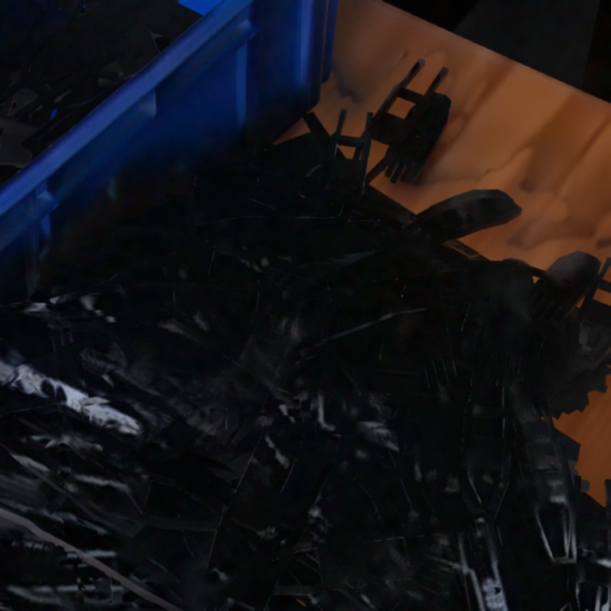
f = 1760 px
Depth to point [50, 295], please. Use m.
0.816 m.
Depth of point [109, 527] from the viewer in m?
0.728 m.
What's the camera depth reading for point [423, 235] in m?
0.895 m.
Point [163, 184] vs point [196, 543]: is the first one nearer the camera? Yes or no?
No.
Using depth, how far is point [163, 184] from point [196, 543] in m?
0.221 m.
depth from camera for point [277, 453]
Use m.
0.759 m.
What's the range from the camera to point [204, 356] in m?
0.783 m.
